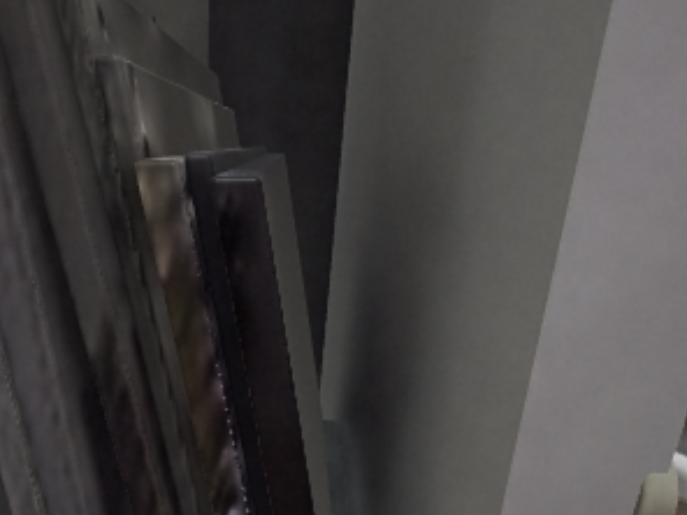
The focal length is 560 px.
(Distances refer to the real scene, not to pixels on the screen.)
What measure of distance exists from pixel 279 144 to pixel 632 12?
59.4cm

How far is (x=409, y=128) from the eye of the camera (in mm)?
284

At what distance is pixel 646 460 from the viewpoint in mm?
126

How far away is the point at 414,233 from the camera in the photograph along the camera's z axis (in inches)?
9.90

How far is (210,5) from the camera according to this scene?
64.8cm

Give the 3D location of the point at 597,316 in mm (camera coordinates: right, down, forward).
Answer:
(54, 13, 118)

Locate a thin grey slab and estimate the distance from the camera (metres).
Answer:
(49, 117), 0.158 metres

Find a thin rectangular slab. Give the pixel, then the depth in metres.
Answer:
(96, 12), 0.181 metres

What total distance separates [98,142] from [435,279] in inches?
4.79

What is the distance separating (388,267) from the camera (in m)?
0.31

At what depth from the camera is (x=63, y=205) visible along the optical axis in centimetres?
16.2

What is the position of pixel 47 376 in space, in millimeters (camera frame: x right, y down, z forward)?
(-91, 37, 165)

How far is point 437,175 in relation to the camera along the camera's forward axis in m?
0.22

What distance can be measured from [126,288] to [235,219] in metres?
0.05

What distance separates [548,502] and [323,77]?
23.91 inches

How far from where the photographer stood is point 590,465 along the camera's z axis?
126mm
